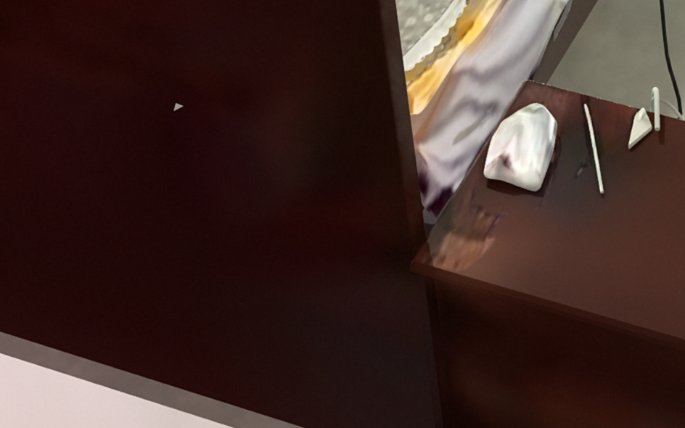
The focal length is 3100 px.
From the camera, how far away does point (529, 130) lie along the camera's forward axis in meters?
4.238

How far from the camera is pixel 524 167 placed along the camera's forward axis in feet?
13.814

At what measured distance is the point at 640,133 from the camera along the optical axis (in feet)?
13.952

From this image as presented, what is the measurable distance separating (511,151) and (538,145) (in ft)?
0.123

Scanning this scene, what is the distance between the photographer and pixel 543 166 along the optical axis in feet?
13.819

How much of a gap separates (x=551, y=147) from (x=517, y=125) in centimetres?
5.8

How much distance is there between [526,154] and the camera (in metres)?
4.219

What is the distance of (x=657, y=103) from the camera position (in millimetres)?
4268

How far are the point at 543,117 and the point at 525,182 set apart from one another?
109 mm

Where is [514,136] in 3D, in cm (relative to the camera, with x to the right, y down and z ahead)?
(23.4, -10.7, 423.4)

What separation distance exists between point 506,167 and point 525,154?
0.034 m

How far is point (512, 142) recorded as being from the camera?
422.6 centimetres

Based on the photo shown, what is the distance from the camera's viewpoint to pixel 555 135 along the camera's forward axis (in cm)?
425.0

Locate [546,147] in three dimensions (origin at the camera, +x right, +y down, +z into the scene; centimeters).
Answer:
(27.7, -9.1, 422.6)
